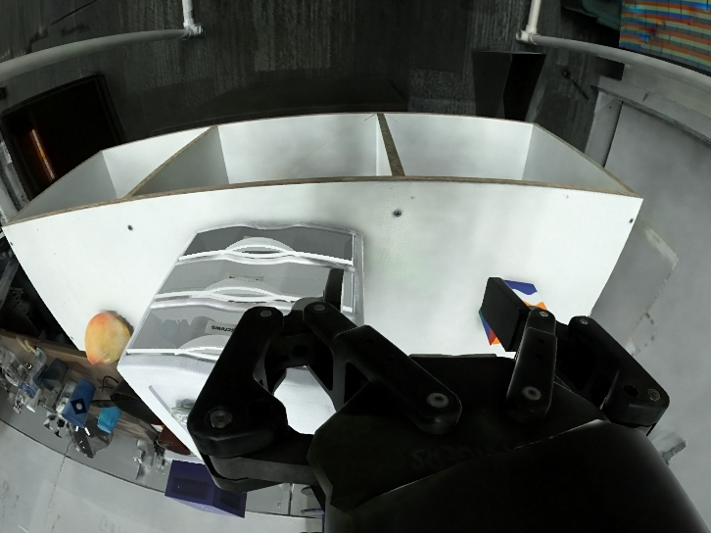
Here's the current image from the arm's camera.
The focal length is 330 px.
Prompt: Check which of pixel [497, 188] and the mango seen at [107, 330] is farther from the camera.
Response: mango seen at [107, 330]

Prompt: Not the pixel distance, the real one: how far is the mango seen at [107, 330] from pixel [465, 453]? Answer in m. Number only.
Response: 0.491

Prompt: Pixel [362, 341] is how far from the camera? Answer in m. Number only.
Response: 0.089

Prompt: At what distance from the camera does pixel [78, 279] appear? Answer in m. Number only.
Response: 0.362

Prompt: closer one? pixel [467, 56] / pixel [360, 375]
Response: pixel [360, 375]

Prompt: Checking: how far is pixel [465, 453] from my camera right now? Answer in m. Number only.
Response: 0.061

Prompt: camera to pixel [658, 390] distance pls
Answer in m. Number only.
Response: 0.067

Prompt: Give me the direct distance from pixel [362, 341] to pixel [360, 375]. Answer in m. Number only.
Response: 0.015

